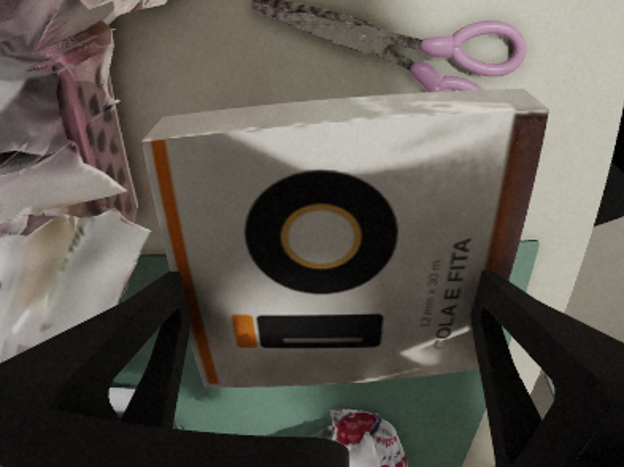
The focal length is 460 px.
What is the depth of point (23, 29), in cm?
14.6
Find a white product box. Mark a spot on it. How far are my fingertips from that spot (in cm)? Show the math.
Where the fingertips would meet: at (331, 282), depth ≈ 14.5 cm
White product box: at (350, 280), depth ≈ 13.5 cm
Ahead = object depth - fingertip depth = 13.5 - 14.5 = -1.0 cm
Right of the fingertips ≈ 0.6 cm
Down from the fingertips ≈ -0.3 cm
Total distance = √(ahead² + right² + down²) = √((-1.0)² + 0.6² + (-0.3)²) = 1.2 cm
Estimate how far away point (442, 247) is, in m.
0.130
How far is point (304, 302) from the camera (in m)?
0.140
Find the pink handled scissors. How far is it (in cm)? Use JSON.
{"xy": [451, 45], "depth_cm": 22.8}
